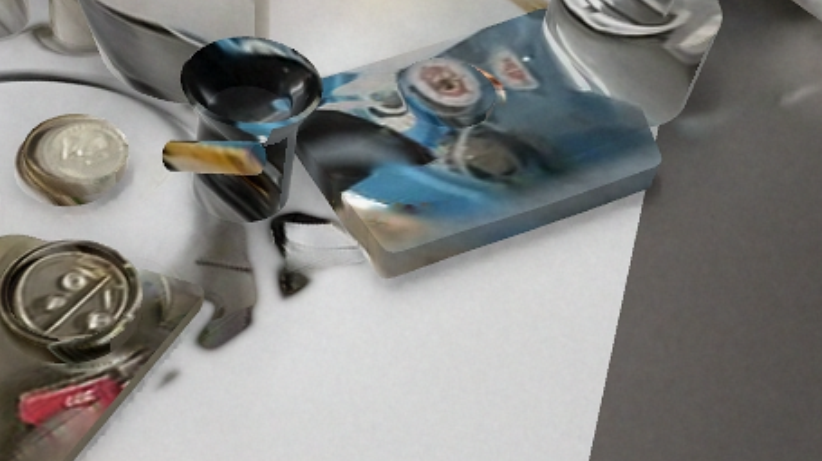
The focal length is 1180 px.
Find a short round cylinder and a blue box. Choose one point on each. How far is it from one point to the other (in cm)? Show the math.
Short round cylinder: at (56, 163), depth ≈ 32.2 cm
Blue box: at (430, 122), depth ≈ 35.4 cm
Gap in the image plane ≈ 10.6 cm
Depth gap = 35.4 - 32.2 = 3.2 cm
Distance = √(gap in the image plane² + depth gap²) = √(10.6² + 3.2²) = 11.1 cm
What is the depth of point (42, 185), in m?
0.32
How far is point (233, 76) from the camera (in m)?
0.32
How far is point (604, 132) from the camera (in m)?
0.36
